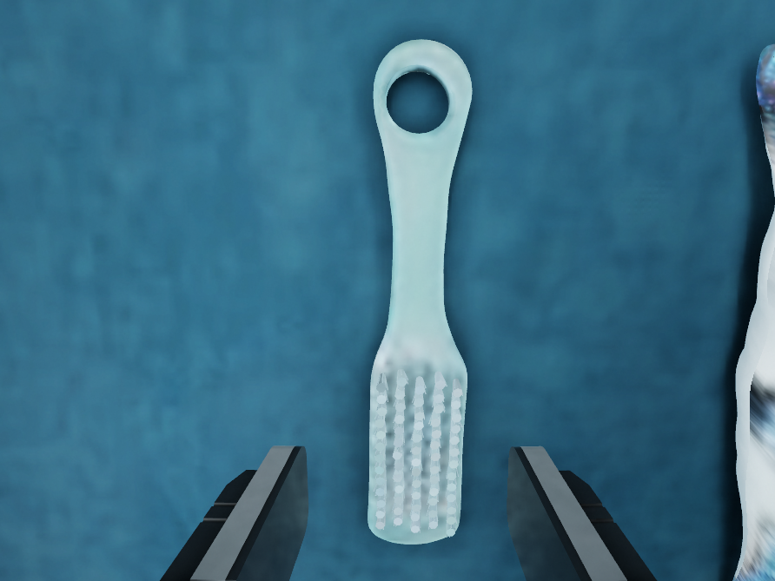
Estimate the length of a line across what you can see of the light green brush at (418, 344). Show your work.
Real span: about 15.4 cm
Edge pixels: (416, 544), (423, 39)
Span in pixels = sqrt((423 - 416)^2 + (544 - 39)^2) = 505 px
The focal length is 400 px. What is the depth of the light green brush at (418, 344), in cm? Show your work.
Depth = focal length * real span / span in pixels = 400 * 15.4 / 505 = 12.2 cm
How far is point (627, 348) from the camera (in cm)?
13.4
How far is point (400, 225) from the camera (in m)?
0.121
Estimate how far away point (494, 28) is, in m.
0.119
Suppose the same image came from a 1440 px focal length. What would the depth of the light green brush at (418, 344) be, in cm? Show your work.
Depth = focal length * real span / span in pixels = 1440 * 15.4 / 505 = 43.9 cm
